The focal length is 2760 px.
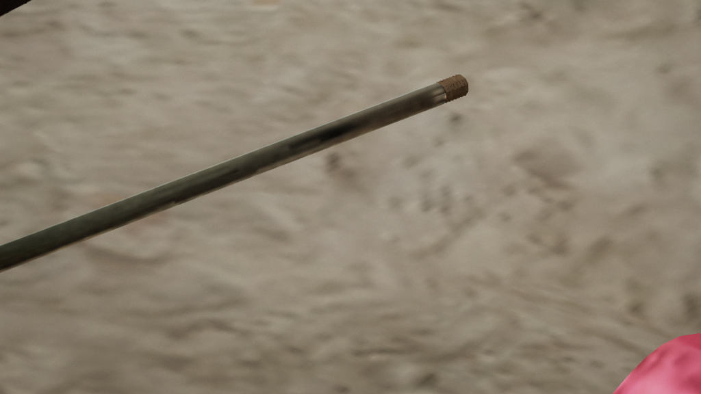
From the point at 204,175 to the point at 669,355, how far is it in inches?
5.11

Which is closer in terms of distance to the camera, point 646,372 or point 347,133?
point 646,372

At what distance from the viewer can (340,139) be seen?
61.2cm

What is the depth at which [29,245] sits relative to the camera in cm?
56.3

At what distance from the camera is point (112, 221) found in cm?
57.5

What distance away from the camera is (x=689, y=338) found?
50.6 cm

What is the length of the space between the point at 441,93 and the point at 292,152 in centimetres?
4.4

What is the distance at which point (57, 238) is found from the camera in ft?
1.860

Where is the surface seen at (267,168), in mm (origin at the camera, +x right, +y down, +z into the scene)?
(-18, -6, 600)

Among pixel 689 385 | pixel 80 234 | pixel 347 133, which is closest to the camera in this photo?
pixel 689 385

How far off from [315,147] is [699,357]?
13.6 cm

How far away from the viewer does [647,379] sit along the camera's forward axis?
50.0 cm

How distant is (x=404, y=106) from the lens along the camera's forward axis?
62.3cm

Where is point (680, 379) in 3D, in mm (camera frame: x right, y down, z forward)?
(59, 33, 496)

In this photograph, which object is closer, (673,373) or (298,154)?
(673,373)

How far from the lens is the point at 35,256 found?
0.565 metres

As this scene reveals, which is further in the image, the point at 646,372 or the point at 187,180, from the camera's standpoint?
the point at 187,180

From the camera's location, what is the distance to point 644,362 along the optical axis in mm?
504

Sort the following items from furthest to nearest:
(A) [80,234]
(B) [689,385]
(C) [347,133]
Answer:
(C) [347,133], (A) [80,234], (B) [689,385]

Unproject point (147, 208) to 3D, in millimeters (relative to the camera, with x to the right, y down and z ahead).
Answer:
(-43, 3, 581)

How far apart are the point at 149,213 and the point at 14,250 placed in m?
0.034
